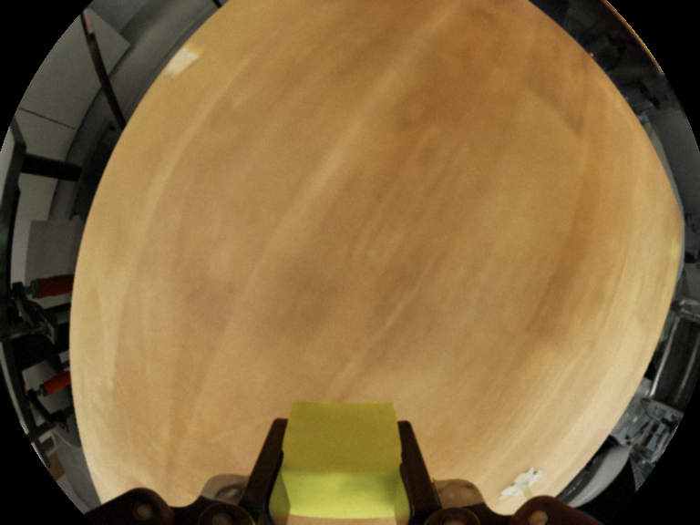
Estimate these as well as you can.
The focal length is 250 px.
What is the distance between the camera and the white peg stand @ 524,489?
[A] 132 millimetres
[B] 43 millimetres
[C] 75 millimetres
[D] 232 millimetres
A
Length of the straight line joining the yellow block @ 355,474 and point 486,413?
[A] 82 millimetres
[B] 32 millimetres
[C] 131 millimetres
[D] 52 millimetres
C
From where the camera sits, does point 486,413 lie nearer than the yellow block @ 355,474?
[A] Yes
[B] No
B
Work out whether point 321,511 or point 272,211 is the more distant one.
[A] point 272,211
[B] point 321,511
A
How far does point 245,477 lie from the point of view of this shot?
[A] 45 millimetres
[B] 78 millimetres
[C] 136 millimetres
A
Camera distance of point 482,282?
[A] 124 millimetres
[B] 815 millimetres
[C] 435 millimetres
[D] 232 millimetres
A
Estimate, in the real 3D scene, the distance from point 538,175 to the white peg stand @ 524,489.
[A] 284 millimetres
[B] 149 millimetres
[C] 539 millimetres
A
